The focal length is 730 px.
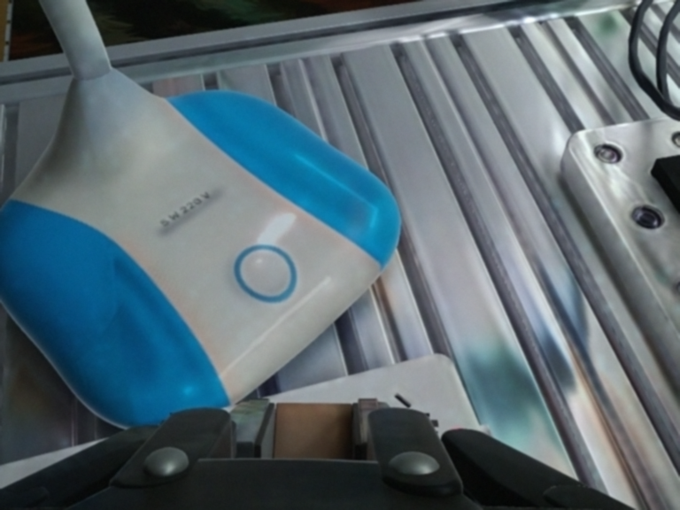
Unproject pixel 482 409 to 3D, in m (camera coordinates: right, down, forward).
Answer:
(0.062, 0.067, 0.317)

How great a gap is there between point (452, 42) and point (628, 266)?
0.209 meters

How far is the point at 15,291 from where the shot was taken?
316mm

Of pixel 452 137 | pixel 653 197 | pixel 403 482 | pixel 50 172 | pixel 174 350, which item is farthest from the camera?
pixel 452 137

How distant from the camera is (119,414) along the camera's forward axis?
289mm

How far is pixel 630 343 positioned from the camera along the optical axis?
13.22 inches

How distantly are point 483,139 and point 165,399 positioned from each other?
9.24 inches

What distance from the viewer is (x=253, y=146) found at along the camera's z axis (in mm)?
352

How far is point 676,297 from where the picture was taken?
33.1 centimetres

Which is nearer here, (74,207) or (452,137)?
(74,207)

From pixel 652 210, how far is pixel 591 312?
65mm

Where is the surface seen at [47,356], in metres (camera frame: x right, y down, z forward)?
(-0.124, 0.043, 0.309)

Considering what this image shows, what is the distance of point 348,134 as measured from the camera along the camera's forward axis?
0.422 m

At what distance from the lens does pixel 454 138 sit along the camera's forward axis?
16.48 inches

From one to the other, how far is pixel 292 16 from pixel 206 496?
0.797m

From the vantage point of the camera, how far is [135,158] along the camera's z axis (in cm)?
33.4

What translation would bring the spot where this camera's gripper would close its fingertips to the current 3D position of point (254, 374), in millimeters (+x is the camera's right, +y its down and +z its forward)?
(-28, 2, 110)

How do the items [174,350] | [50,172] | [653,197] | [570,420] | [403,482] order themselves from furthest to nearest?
[653,197]
[50,172]
[570,420]
[174,350]
[403,482]

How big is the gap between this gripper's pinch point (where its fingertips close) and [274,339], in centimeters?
11.4

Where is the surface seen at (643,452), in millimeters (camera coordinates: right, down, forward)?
(126, 82, 304)

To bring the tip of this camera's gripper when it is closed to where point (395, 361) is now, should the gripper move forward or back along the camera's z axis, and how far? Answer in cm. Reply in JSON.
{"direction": "forward", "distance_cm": 14.1}

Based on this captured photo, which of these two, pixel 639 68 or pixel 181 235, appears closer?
pixel 181 235

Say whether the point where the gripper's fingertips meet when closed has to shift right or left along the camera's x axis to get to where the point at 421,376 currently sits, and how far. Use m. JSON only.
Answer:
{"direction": "right", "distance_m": 0.039}

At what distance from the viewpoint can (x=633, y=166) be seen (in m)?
0.381

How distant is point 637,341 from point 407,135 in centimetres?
16.9

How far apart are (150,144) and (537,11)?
291mm

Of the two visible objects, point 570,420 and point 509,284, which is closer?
point 570,420
